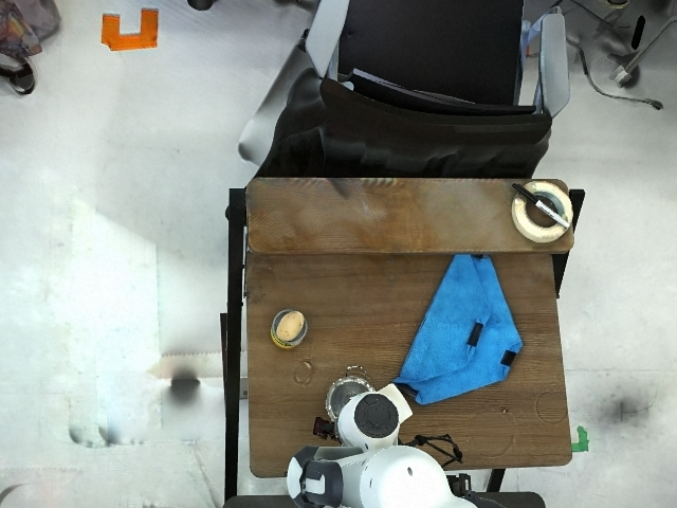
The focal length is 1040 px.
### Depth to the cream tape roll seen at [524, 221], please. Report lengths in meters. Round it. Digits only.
2.0

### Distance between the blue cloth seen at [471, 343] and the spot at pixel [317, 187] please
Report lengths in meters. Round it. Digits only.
0.4

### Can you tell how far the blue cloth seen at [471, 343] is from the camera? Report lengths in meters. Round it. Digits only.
2.0

